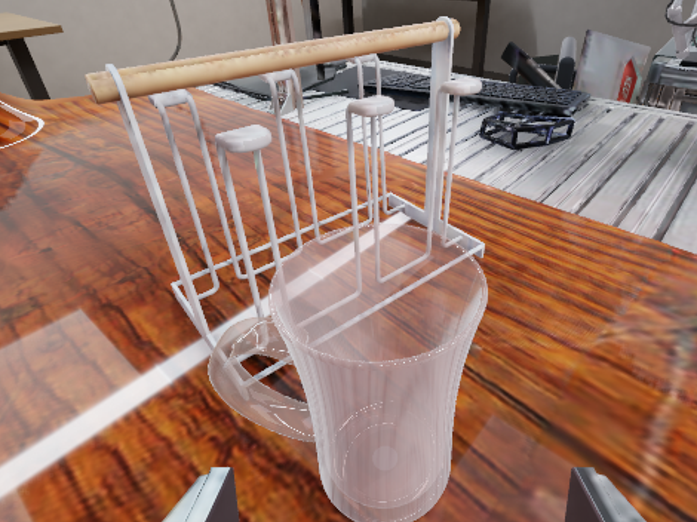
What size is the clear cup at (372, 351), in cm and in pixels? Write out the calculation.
Physical span ≈ 10.2 cm
Endpoints: (280, 264), (452, 427)
Apparent span = √((452 − 280)² + (427 − 264)²) = 237 px
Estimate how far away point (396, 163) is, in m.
0.57
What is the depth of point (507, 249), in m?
0.41
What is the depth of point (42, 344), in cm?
32.1
